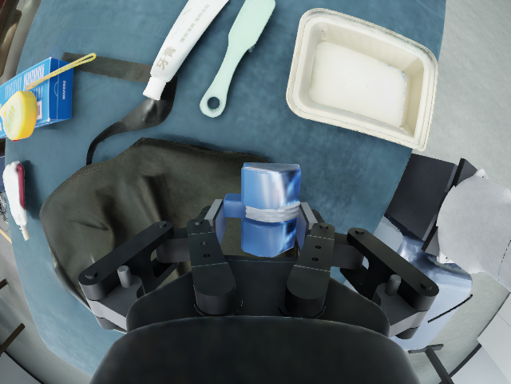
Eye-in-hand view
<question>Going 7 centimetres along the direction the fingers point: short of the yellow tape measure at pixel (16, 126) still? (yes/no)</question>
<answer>no</answer>
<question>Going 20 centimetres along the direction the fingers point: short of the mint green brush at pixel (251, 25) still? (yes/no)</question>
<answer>no</answer>
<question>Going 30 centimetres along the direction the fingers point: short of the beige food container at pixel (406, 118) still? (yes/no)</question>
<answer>no</answer>
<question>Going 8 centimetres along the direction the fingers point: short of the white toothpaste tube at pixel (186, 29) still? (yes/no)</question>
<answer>yes</answer>
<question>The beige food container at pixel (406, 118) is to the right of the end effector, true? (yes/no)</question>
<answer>yes</answer>
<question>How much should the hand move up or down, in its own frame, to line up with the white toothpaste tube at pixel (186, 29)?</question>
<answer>up 18.1 centimetres</answer>
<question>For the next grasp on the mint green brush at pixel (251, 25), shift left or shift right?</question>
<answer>left</answer>
